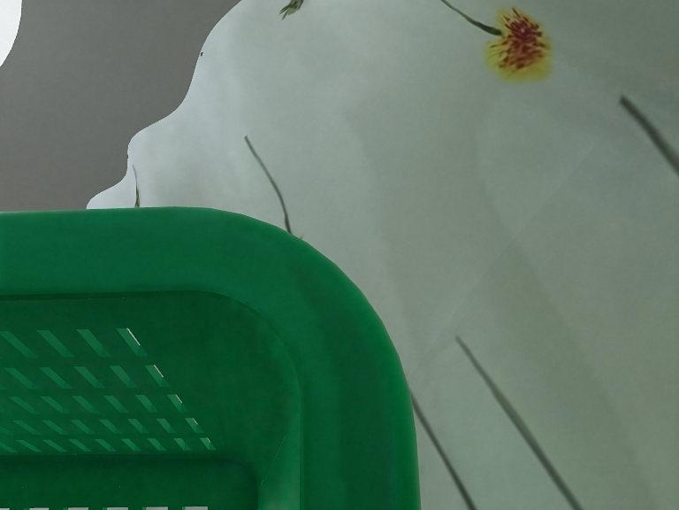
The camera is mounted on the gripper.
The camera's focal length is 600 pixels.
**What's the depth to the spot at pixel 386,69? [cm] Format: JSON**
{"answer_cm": 43.6}

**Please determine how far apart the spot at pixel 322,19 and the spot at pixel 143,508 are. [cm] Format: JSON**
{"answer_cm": 47.8}

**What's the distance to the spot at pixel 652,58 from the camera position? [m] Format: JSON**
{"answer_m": 0.235}

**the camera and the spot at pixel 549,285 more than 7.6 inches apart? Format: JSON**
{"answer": true}

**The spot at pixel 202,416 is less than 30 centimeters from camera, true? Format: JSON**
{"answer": true}

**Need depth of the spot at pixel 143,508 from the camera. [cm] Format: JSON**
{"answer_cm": 17.5}

